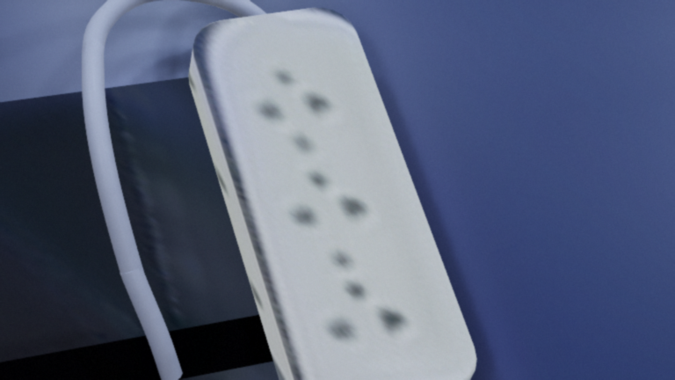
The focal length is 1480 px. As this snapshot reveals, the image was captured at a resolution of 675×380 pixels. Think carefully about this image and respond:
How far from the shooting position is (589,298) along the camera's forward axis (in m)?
0.500

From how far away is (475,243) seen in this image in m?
0.503

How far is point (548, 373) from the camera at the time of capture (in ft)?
1.582

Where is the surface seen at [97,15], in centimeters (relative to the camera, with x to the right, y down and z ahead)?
(-7.5, -5.5, 46.4)

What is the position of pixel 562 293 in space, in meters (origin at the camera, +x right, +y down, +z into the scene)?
(0.076, 0.035, 0.499)

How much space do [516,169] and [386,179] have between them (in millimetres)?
62

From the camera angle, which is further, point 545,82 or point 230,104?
point 545,82

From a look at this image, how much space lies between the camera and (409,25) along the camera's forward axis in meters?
0.546

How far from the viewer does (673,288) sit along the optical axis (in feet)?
1.666

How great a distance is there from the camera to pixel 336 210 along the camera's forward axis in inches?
18.58

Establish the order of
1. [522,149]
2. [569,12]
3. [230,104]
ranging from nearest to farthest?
[230,104] < [522,149] < [569,12]

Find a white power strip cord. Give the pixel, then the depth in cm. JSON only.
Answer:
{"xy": [109, 184], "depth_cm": 43.3}

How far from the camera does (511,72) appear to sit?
0.544 meters

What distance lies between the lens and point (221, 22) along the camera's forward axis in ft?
1.648

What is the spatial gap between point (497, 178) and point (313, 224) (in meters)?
0.082

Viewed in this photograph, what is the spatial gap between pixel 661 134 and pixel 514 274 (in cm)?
8.7

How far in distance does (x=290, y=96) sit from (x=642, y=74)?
0.473 feet

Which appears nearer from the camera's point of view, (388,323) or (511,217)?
(388,323)
